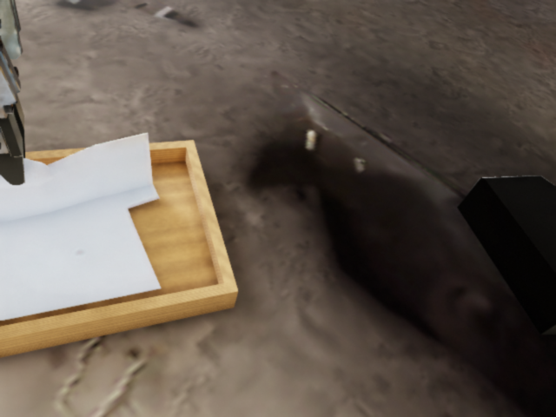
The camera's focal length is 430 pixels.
which nearer the wooden tray near (103,315) or the white sheet near (61,219):
wooden tray
straight-line distance the white sheet near (61,219) to the wooden tray near (103,315) (inches):
4
nearest pick (the point at (115,197), the point at (469,214)):
point at (115,197)
the point at (68,177) range from camera (inches):
11
depth reading for the point at (52,166) (inches):
11
depth at the point at (527,271) (inches):
14
true distance the point at (469,214) to the point at (52,166) (inches):
14
